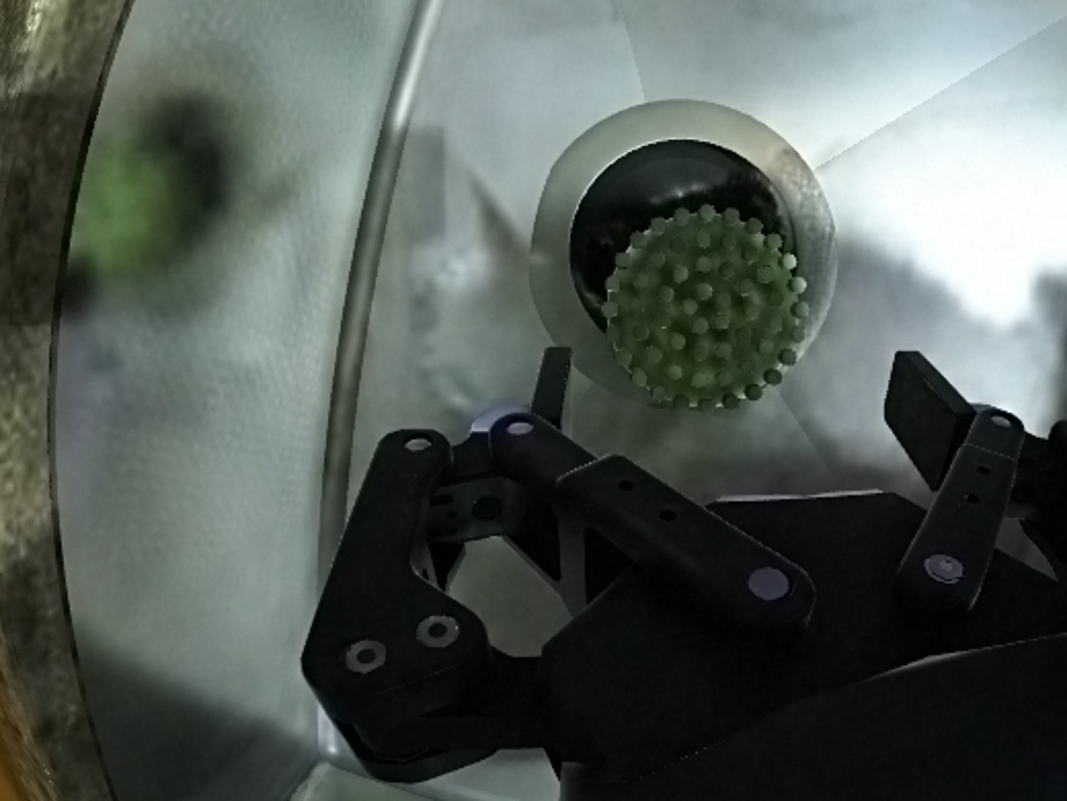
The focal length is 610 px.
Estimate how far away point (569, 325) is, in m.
0.219
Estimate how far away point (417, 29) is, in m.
0.211
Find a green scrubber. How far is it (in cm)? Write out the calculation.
Location: (672, 327)
Edges: (667, 400), (742, 222)
Size in pixels = sqrt((742 - 667)^2 + (400 - 222)^2) = 193 px
True size ≈ 6.1 cm
Distance from the camera = focal length * true size / size in pixels = 610 * 6.1 / 193 = 19.3 cm
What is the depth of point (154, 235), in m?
0.106
